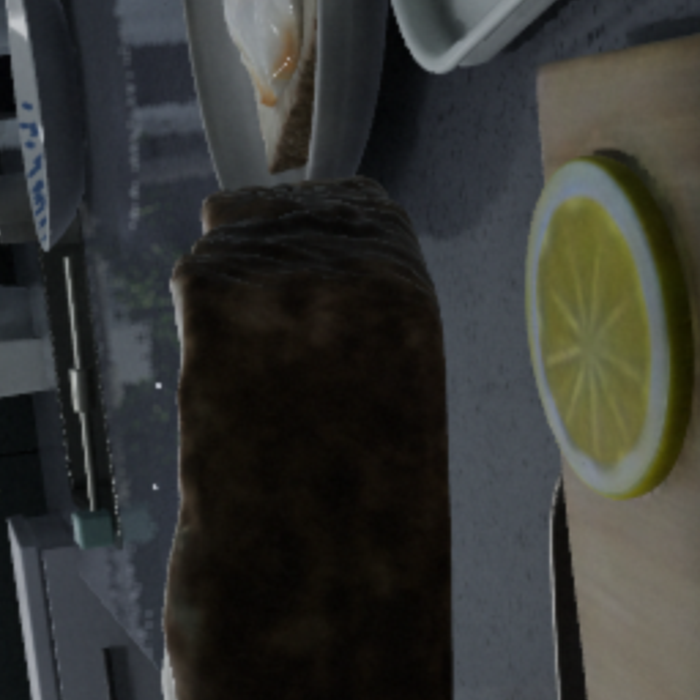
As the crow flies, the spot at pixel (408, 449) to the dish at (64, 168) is 1140 millimeters.
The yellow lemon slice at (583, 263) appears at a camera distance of 256 millimeters.
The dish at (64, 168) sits 1202 millimeters from the camera.
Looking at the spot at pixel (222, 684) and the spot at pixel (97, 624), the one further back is the spot at pixel (97, 624).
